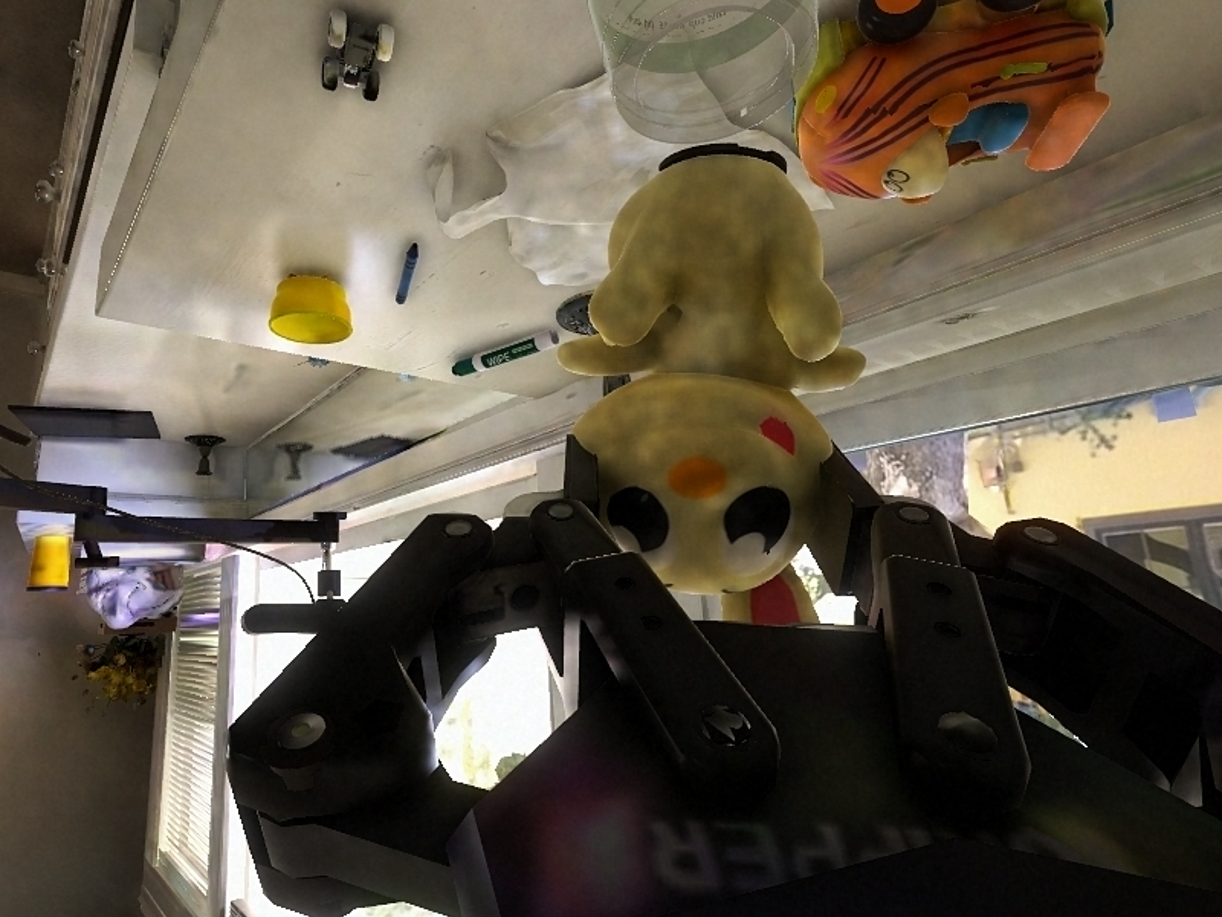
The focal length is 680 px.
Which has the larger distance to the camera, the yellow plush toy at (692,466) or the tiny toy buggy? The tiny toy buggy.
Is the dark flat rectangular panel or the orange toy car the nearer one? The orange toy car.
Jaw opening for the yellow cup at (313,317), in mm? 53 mm.
